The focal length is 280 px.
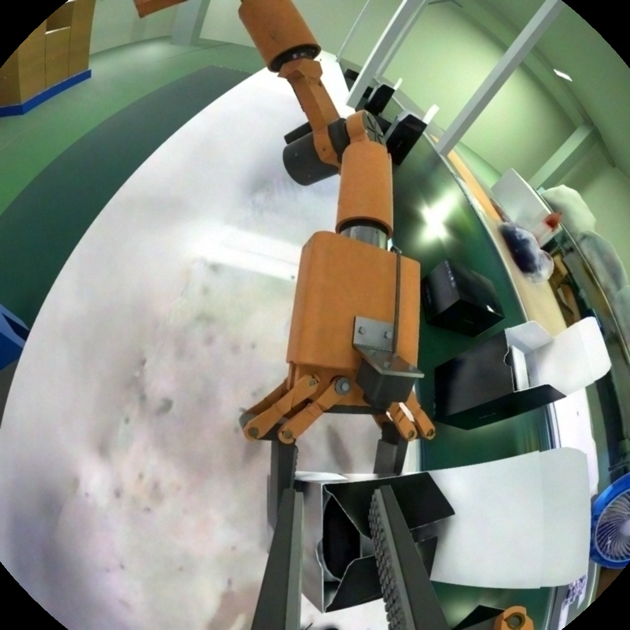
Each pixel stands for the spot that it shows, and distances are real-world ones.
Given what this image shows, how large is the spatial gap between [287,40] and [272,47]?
1.5 cm

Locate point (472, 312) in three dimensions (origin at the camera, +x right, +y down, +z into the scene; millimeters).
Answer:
(219, -3, 339)

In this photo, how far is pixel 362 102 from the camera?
1.008m

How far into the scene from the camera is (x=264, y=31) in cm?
16.2

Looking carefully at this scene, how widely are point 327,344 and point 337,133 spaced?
192mm

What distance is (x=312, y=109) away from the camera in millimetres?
213

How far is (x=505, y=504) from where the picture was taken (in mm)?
87

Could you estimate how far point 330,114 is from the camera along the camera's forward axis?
225mm

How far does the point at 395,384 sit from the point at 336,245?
0.088 m

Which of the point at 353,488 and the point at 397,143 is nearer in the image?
the point at 353,488

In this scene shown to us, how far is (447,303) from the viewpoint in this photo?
0.335m

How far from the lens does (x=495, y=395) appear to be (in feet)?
0.723

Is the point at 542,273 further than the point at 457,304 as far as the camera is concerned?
Yes

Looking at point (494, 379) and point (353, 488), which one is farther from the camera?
point (494, 379)

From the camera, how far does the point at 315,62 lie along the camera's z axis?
0.197 metres

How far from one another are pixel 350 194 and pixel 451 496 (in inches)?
8.08

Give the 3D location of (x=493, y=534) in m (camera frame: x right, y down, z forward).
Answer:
(0.087, 0.107, 0.083)
